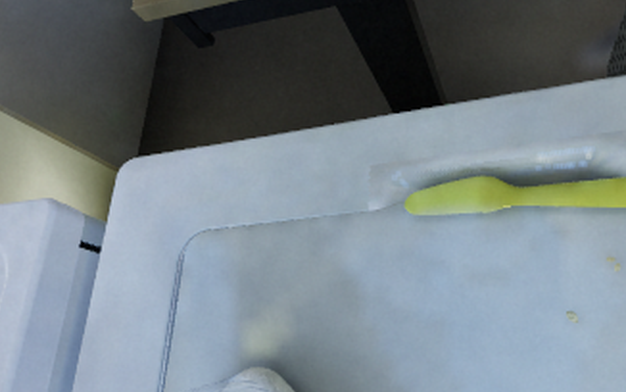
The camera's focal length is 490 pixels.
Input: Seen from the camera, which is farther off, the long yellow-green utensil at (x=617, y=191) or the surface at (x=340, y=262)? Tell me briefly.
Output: The surface at (x=340, y=262), by depth.
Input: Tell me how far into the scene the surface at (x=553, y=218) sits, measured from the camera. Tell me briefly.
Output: 29.5 cm from the camera.
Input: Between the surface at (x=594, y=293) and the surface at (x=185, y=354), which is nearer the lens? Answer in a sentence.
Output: The nearer one is the surface at (x=594, y=293).
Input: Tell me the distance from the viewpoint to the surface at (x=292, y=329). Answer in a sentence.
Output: I'd say 34.0 cm.
